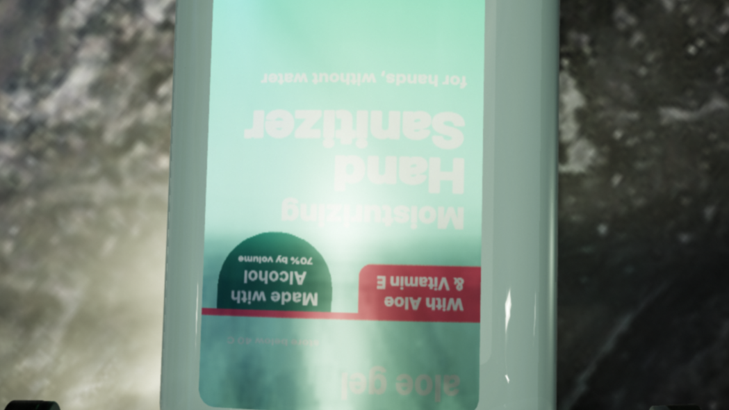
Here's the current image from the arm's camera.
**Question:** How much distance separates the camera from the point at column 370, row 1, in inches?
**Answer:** 6.4

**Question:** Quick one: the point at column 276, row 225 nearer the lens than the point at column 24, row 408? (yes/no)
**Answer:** No

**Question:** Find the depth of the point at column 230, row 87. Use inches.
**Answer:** 6.5

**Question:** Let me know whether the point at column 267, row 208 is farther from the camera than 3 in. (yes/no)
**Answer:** Yes

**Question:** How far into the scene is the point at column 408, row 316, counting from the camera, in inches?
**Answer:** 6.2

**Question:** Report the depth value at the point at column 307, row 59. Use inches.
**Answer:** 6.4

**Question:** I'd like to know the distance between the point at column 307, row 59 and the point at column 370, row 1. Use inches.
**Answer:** 0.6

